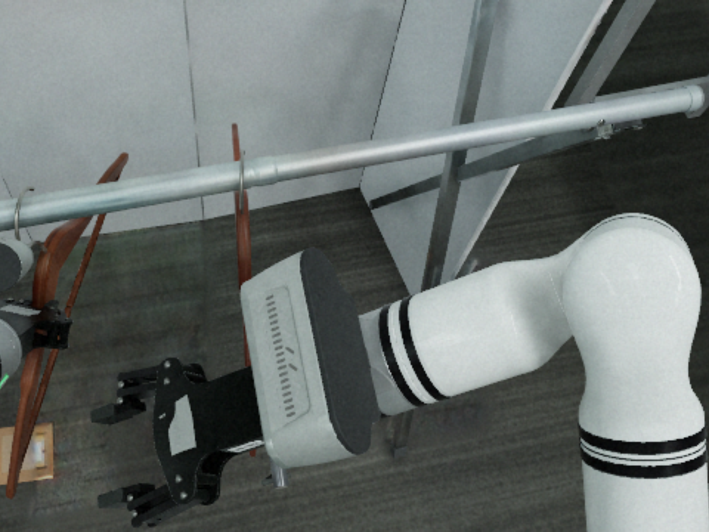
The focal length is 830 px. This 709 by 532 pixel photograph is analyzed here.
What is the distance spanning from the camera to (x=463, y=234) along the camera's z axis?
1.637 m

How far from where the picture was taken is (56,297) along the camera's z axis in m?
1.937

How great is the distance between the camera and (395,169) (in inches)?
73.84

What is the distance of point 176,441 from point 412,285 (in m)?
1.545

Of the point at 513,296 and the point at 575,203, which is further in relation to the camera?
the point at 575,203

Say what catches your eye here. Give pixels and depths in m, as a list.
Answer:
- metal clothes rack (559, 135): 0.974 m
- brown wooden hanger (22, 439): 0.799 m

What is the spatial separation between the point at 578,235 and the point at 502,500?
0.725 meters

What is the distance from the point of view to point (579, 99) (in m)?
2.112

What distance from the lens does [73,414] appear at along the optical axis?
1.827 m

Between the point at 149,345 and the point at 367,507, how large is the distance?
62.1cm

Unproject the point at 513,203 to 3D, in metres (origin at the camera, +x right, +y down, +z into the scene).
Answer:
(0.418, -0.166, 2.201)

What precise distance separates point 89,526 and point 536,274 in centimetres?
156.2

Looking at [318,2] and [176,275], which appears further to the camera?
[176,275]

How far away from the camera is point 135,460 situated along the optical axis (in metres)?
1.802

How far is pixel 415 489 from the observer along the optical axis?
1853 mm

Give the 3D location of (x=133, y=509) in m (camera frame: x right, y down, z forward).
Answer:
(-0.134, 0.147, 0.496)

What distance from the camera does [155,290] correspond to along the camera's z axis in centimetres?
197.5
